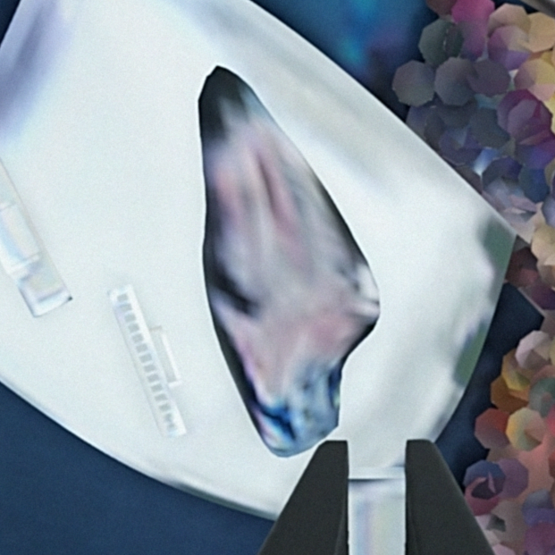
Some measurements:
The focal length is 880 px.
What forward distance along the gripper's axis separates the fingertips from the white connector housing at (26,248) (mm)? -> Approximately 65 mm
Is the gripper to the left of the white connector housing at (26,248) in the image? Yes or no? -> No
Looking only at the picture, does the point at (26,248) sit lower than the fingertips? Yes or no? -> No
